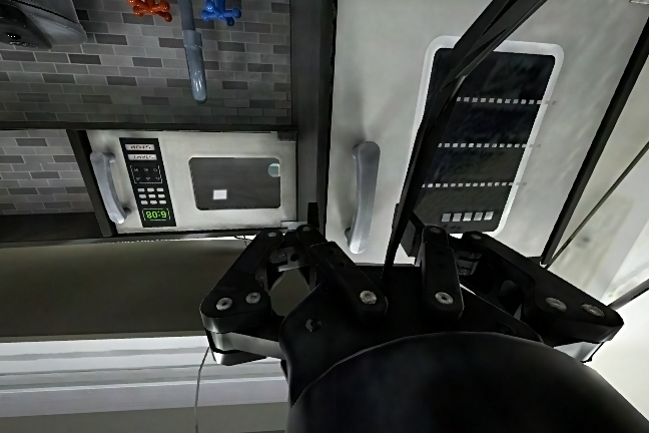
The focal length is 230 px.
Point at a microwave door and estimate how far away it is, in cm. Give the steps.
Location: (124, 167)
Edges: (191, 131), (191, 230)
Apparent size = 230 - 131 = 99 px
True size ≈ 15.0 cm
Distance from the camera = focal length × true size / apparent size = 230 × 15.0 / 99 = 34.8 cm
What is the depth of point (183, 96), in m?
0.40
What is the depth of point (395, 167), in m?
0.21
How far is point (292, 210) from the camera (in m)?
0.38
